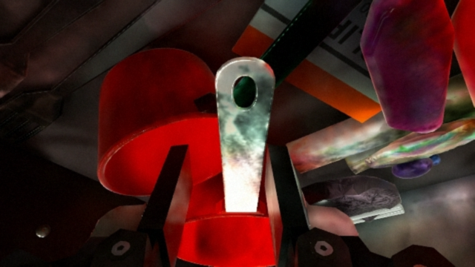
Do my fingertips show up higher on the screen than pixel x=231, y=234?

Yes.

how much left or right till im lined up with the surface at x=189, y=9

14 mm to the left.

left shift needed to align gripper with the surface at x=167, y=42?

Yes.

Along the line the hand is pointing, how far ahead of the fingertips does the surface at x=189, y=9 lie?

Approx. 28 mm.

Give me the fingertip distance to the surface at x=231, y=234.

Approx. 116 mm.

